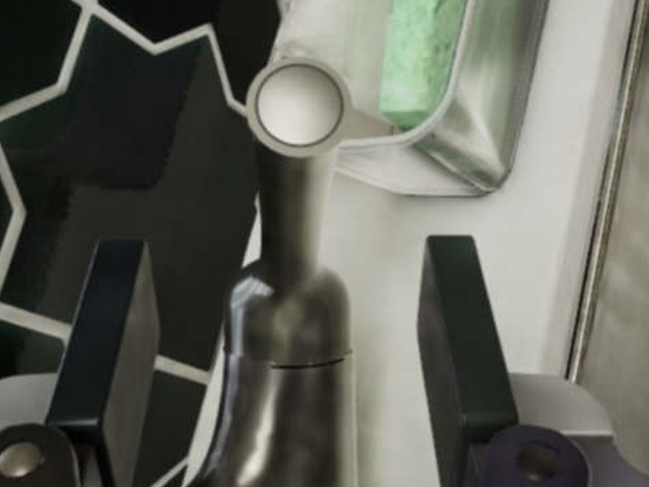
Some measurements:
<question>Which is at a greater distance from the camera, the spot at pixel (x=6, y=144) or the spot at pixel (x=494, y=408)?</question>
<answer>The spot at pixel (x=6, y=144)</answer>
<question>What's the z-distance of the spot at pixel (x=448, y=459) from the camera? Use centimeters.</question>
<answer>11.6 cm</answer>
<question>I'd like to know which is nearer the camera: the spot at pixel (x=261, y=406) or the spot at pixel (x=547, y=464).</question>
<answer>The spot at pixel (x=547, y=464)</answer>
